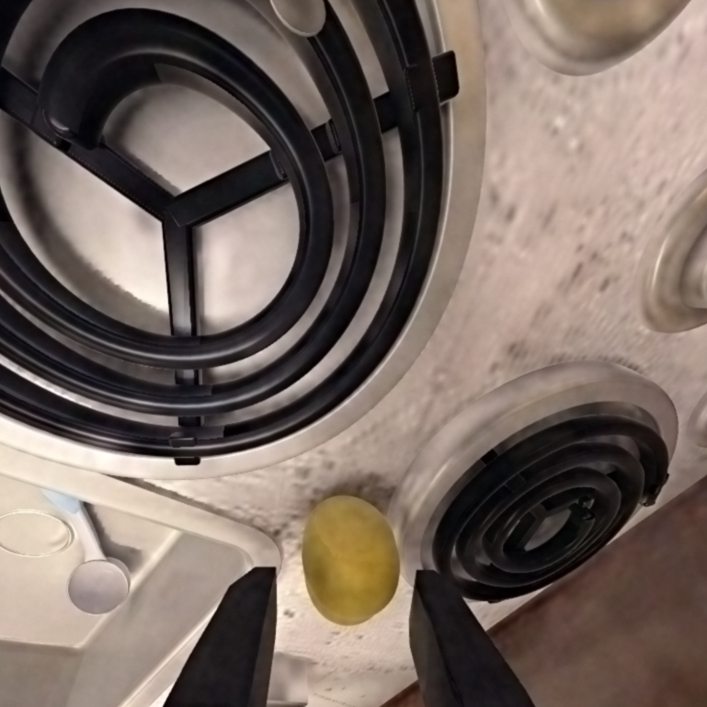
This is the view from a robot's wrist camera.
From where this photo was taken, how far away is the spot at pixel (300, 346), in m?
I'd estimate 0.063m.
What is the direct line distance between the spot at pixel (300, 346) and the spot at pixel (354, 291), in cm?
It comes to 1.6cm.
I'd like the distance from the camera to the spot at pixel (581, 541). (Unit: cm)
Around 13.1cm.
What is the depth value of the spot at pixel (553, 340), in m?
0.108m or so.
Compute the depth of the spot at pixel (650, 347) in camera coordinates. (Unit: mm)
124mm or so.
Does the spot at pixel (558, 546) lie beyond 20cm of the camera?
no
